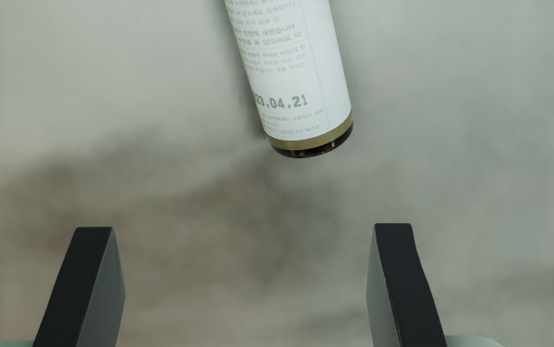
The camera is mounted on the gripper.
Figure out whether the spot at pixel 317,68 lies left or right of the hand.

right

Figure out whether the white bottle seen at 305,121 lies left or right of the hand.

right

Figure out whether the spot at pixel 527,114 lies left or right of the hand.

right

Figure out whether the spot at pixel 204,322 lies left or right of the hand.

left

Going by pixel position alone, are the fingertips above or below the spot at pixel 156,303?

above

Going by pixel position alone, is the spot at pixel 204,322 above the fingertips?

no

